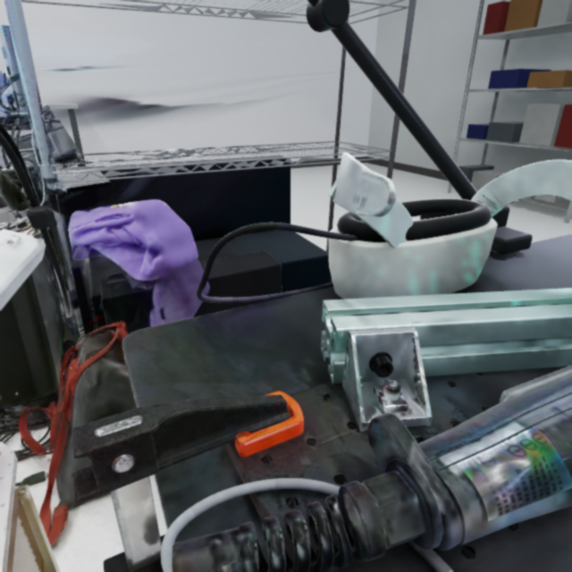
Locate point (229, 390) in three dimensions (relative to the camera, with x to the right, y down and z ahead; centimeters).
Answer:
(-3.7, 6.7, 26.0)

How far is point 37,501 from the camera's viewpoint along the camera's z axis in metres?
0.968

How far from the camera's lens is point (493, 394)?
240 millimetres

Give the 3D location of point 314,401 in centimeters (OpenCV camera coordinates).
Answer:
(1.6, 6.7, 23.3)

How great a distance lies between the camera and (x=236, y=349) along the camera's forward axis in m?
0.302

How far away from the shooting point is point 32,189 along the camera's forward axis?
305 mm

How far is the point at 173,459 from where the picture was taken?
0.183 m

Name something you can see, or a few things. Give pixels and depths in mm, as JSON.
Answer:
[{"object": "headset", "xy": [427, 231], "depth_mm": 336}]

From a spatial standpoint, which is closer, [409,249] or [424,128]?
[409,249]

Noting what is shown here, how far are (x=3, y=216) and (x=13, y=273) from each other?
1.235 meters

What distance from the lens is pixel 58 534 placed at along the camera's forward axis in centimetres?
87.5

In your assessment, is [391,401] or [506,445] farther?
[391,401]

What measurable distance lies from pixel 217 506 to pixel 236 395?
0.252 ft

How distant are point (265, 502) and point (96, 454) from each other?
0.073m

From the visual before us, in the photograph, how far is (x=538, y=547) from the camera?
157 millimetres

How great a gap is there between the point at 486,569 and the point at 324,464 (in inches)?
2.89

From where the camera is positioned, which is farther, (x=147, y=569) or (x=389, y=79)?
(x=389, y=79)

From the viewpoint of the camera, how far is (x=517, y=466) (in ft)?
0.465
